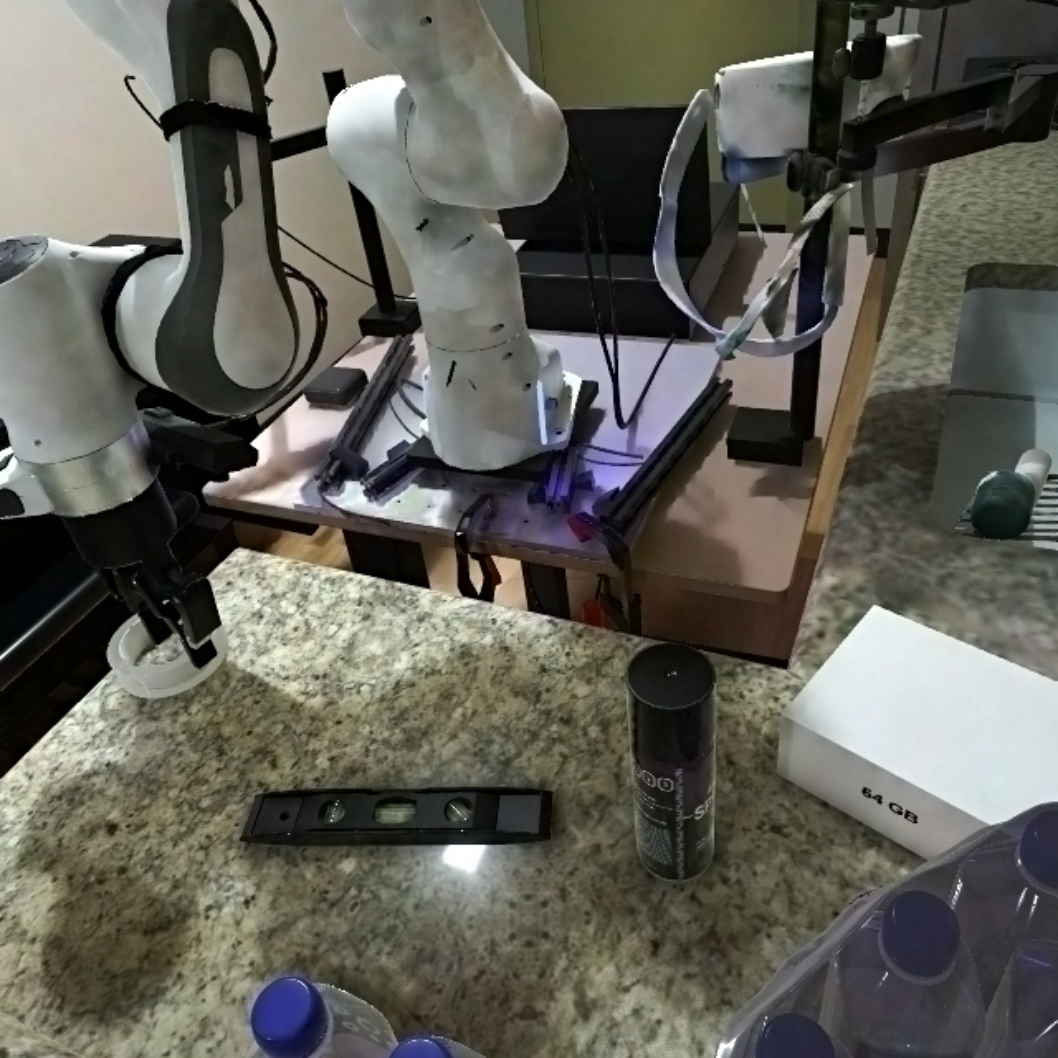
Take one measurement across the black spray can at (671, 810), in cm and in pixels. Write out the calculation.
True span ≈ 4.9 cm
Opposite edges: (634, 811), (713, 809)
Span in pixels = √((713 - 634)² + (811 - 809)²) = 79 px
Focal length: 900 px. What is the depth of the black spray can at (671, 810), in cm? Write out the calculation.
Depth = focal length · true span / span in pixels = 900 · 4.9 / 79 = 55.8 cm
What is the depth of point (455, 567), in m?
2.227
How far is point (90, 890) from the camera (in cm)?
64.4
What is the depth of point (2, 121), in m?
1.822
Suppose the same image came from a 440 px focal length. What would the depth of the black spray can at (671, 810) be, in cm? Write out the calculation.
Depth = focal length · true span / span in pixels = 440 · 4.9 / 79 = 27.3 cm
